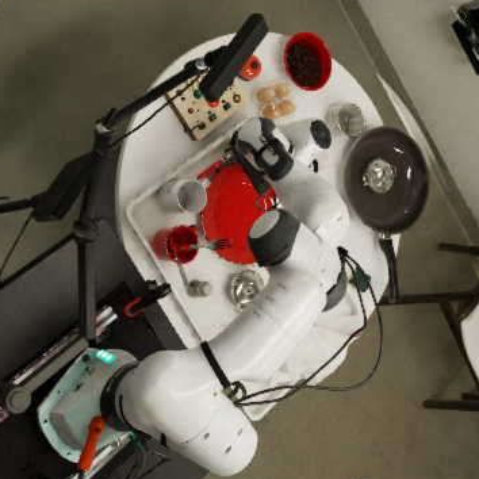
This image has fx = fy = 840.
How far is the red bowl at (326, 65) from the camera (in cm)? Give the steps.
Physical size ≈ 15.9 cm
Edges: (306, 32), (306, 90)
Apparent size = 90 − 32 = 58 px
Distance = focal length × physical size / apparent size = 840 × 15.9 / 58 = 230.3 cm
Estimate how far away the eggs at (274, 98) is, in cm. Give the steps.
Physical size ≈ 10.9 cm
Edges: (269, 82), (282, 120)
Apparent size = √((282 − 269)² + (120 − 82)²) = 40 px
Distance = focal length × physical size / apparent size = 840 × 10.9 / 40 = 228.9 cm
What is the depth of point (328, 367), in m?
2.18
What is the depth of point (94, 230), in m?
1.31
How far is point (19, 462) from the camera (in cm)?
157.6
